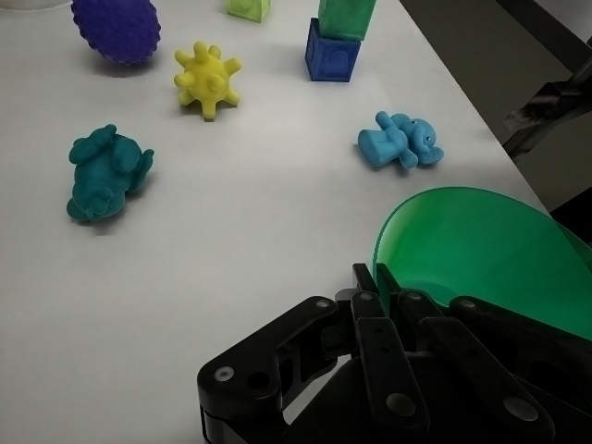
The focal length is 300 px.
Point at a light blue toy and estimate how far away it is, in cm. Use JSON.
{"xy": [422, 136], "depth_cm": 31.4}
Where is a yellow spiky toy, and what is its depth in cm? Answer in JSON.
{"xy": [207, 80], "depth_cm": 29.9}
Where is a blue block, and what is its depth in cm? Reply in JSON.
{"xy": [335, 53], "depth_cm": 36.3}
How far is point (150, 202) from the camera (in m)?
0.267
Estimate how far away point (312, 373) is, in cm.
11.1
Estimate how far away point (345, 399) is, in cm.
7.4
